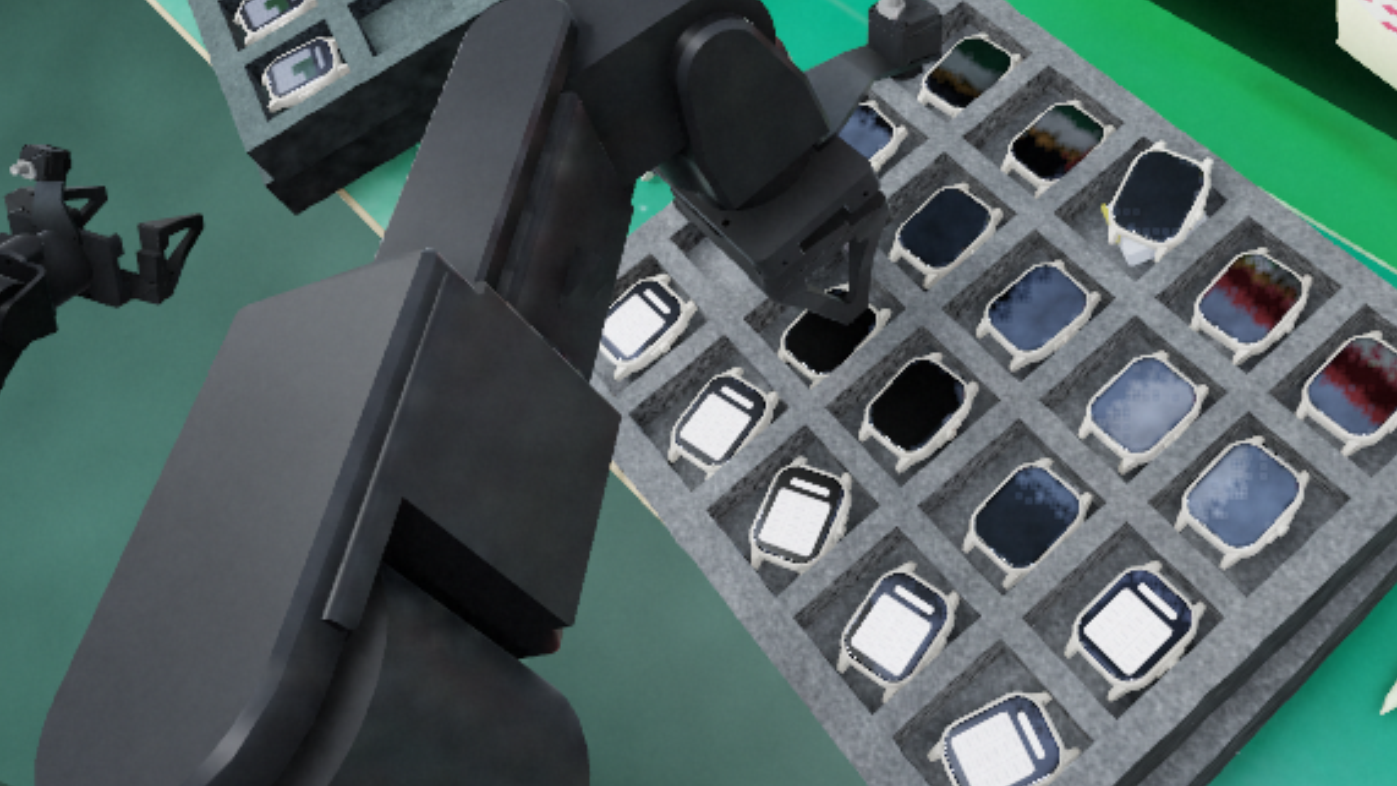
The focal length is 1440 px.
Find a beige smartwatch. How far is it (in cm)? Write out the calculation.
Location: (1116, 632)
Edges: (1096, 670), (1176, 590)
Size in the image = sqrt((1176 - 1096)**2 + (670 - 590)**2) = 113 px
Real size ~ 4.7 cm
Distance from the camera = focal length * real size / size in the image = 1440 * 4.7 / 113 = 59.9 cm
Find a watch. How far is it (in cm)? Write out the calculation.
Location: (1261, 304)
Edges: (1220, 342), (1284, 265)
Size in the image = sqrt((1284 - 1220)**2 + (342 - 265)**2) = 100 px
Real size ~ 4.8 cm
Distance from the camera = focal length * real size / size in the image = 1440 * 4.8 / 100 = 69.1 cm
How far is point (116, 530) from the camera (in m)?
1.761
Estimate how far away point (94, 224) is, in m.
2.050
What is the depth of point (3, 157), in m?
2.173
